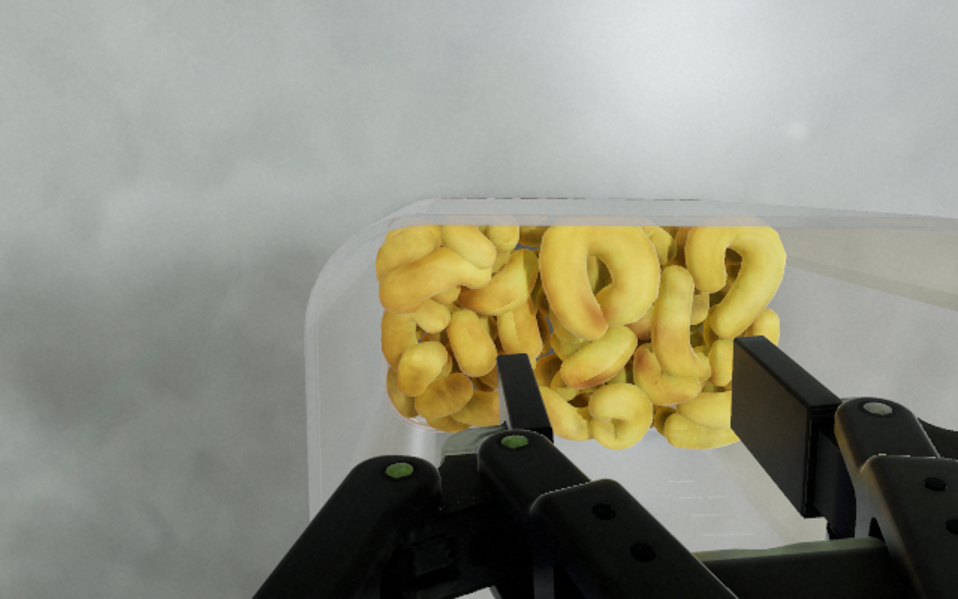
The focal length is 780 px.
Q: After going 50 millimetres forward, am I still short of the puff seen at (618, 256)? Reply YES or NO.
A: YES
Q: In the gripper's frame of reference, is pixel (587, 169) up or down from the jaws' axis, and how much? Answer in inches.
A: up by 1.0 inches
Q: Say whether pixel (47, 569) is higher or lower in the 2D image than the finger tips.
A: lower
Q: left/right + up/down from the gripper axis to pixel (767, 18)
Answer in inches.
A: right by 3.3 inches / up by 3.2 inches
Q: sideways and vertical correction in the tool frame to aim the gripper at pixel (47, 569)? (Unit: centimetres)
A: left by 20.9 centimetres / down by 13.7 centimetres
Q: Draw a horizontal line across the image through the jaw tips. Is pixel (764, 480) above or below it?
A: below
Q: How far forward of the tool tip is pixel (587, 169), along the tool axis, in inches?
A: 6.0 inches
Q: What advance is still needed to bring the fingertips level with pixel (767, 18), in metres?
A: 0.160 metres
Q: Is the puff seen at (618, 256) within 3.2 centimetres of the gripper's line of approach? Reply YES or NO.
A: YES
